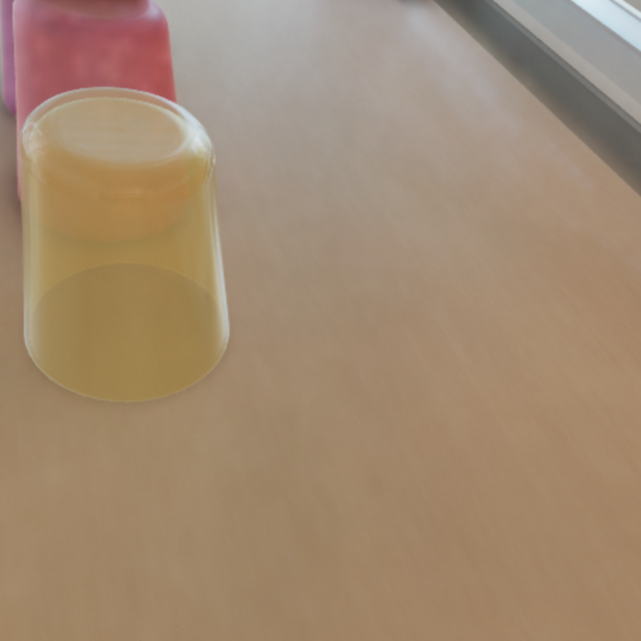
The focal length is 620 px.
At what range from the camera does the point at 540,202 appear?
14.65 inches

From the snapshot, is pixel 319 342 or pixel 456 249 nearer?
pixel 319 342

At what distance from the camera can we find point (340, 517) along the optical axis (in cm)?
20.3

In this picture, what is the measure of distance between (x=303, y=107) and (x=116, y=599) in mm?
311

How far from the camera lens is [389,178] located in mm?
358

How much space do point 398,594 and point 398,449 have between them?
0.178 ft

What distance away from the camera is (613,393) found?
0.269 meters

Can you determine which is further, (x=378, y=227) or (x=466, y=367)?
(x=378, y=227)

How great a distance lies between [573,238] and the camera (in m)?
0.351

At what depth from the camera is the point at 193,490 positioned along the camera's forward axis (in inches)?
7.87

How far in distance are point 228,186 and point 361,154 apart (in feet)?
0.295

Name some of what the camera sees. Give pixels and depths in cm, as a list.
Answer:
- yellow plastic cup (151, 337): 20.4 cm

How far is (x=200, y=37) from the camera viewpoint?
0.437 m

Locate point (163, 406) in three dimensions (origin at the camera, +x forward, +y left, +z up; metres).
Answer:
(0.221, 0.056, -0.031)

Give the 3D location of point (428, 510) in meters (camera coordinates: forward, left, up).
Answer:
(0.211, -0.038, -0.066)

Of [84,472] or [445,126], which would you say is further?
[445,126]

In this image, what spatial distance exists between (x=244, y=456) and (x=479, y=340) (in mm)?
123

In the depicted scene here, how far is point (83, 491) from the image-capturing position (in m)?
0.193
